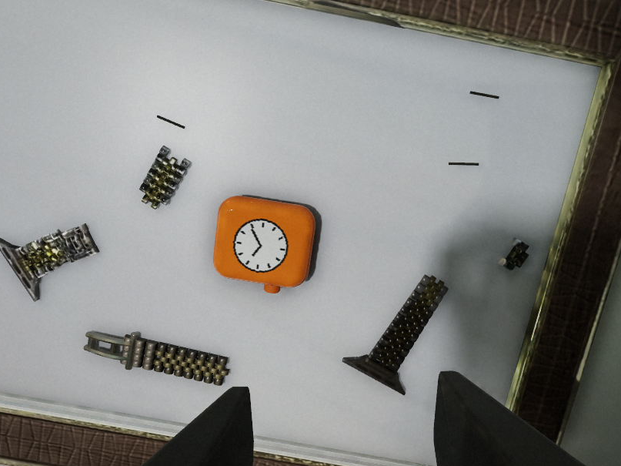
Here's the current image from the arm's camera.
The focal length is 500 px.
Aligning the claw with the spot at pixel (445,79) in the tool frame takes 4.3 cm right and 3.9 cm up.
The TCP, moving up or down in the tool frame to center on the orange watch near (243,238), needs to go 2.1 cm down.
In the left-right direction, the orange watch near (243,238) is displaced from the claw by 3.9 cm left.
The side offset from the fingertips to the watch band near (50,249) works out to 12.5 cm left.
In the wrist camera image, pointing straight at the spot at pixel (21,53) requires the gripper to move up.
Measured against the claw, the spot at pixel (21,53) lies left.
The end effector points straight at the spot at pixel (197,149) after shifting 5.9 cm left and 1.1 cm up.
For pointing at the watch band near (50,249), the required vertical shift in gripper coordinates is down.
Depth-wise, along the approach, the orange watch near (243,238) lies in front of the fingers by 12.3 cm.
